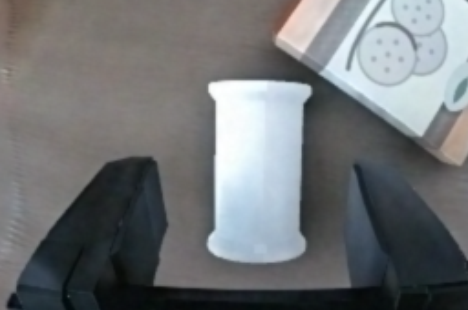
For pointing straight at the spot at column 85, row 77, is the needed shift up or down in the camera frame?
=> up
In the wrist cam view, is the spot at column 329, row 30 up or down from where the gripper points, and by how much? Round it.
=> up by 4 cm
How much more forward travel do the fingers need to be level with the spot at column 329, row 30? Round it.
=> approximately 3 cm
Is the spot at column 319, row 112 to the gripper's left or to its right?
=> right
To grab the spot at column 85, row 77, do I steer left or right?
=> left
